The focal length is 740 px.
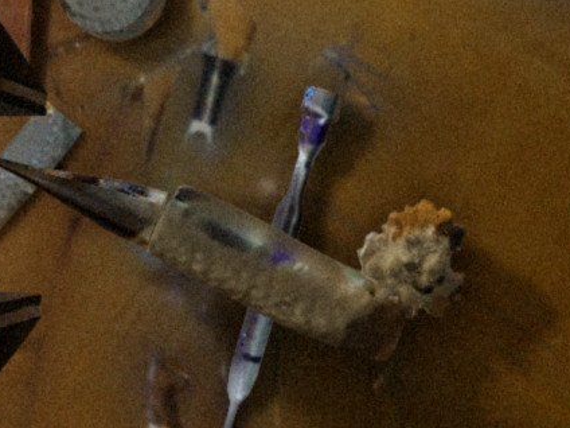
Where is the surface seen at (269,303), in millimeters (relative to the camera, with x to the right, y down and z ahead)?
(-4, 22, 184)

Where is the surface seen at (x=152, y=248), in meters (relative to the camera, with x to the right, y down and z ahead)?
(-0.033, 0.009, 0.186)

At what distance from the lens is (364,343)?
185mm

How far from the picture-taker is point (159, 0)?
20.9 centimetres

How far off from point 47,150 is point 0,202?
2.1 cm

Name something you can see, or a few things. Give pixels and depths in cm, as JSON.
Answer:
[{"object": "precision screwdriver", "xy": [327, 105], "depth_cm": 19.6}]

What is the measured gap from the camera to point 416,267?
7.12 inches

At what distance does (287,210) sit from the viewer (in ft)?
0.65

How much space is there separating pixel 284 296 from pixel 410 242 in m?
0.03

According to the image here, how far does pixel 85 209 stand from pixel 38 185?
0.01m

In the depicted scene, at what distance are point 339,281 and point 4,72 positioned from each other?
0.09 metres

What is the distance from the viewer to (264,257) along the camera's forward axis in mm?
183

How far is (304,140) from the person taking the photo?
0.20 m

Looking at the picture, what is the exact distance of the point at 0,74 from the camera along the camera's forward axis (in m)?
0.15

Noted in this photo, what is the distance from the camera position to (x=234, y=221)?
185 millimetres
